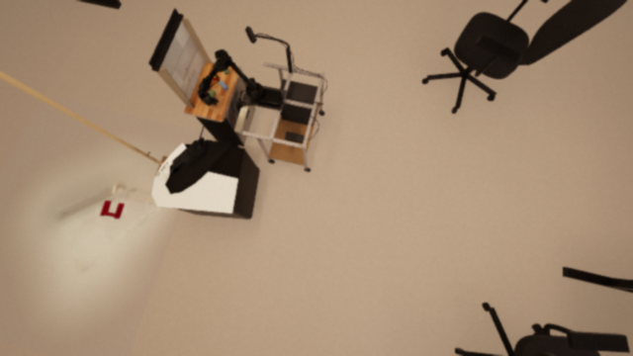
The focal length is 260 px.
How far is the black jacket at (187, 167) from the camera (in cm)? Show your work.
Real size: about 43.8 cm
Endpoints: (165, 185), (223, 139)
Size in pixels = sqrt((223 - 165)^2 + (185 - 139)^2) = 74 px
Distance = focal length * real size / size in pixels = 260 * 43.8 / 74 = 153.9 cm
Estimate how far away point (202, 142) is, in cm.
158.2
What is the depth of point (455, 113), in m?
2.228
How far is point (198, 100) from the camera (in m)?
1.651
